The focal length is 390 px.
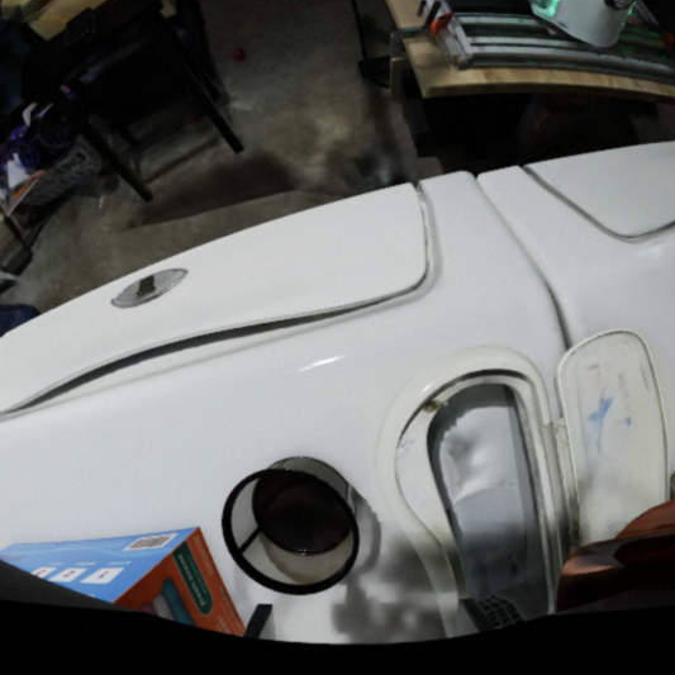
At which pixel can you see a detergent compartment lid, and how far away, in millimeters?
(622, 438), 233 millimeters

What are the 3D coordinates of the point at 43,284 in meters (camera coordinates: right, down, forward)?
(-1.279, -0.230, 1.340)

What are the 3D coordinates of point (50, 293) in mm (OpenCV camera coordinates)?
(-1227, -188, 1332)

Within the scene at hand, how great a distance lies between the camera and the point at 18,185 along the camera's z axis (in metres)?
1.07

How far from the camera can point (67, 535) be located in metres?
0.28

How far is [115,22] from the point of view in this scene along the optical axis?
2.050 feet

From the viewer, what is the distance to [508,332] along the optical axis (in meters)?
0.26

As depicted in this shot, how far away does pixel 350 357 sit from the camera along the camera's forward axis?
0.884ft

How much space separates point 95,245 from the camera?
1316 millimetres

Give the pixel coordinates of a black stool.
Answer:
(138,1)

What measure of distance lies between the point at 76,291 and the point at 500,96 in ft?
5.62

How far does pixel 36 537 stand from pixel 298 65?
1.64 m

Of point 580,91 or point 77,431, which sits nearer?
point 77,431

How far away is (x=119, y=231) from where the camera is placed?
1.30 meters

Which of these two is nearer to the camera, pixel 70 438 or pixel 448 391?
pixel 448 391

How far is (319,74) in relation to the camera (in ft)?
4.13

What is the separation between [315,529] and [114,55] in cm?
159.1

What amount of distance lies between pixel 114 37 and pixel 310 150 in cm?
76.0

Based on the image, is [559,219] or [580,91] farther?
[580,91]

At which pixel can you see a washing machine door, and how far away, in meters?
(666, 179), 0.290 meters

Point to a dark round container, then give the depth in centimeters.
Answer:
(262, 528), 26.1 centimeters
